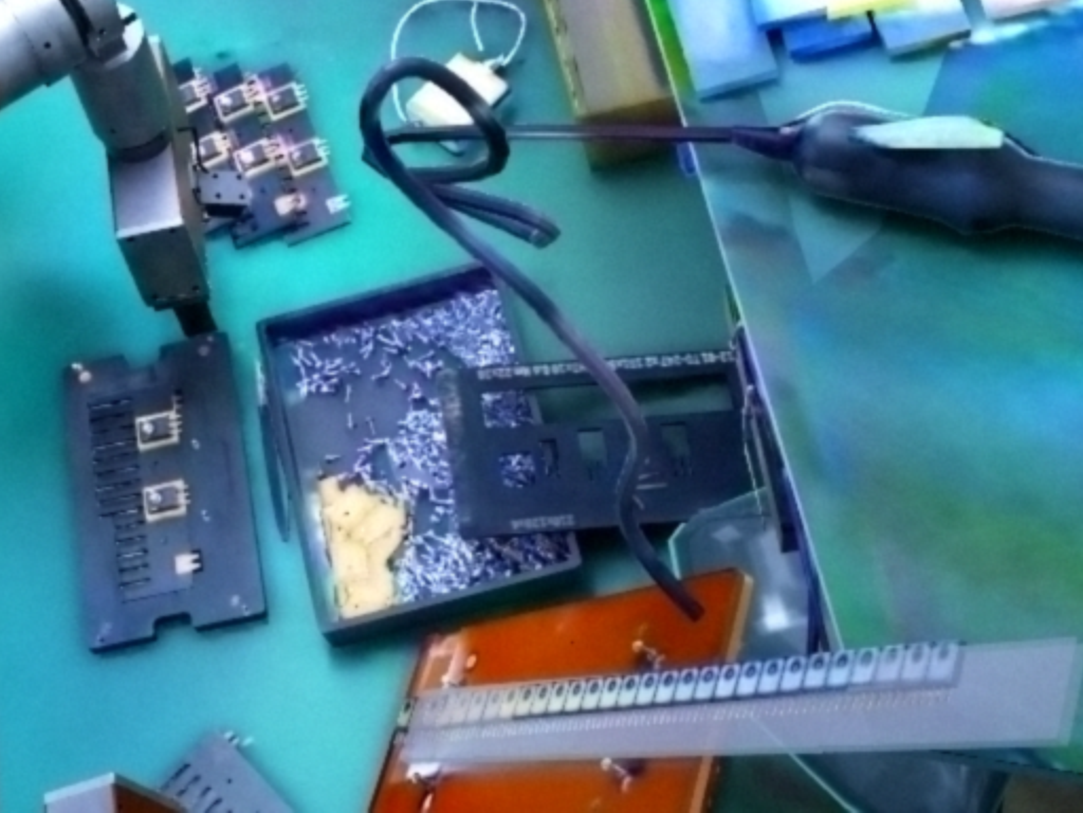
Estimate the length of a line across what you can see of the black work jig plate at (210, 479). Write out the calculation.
Physical size ~ 12.2 cm
Edges: (74, 504), (249, 480)
Size in pixels = sqrt((249 - 74)**2 + (504 - 480)**2) = 177 px
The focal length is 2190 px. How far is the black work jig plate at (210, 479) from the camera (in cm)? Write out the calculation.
Depth = focal length * physical size / size in pixels = 2190 * 12.2 / 177 = 150.9 cm
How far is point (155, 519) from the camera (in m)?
1.476
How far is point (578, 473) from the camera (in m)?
1.406
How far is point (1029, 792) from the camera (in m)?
1.259
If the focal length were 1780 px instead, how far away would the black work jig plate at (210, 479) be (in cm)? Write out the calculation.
Depth = focal length * physical size / size in pixels = 1780 * 12.2 / 177 = 122.7 cm
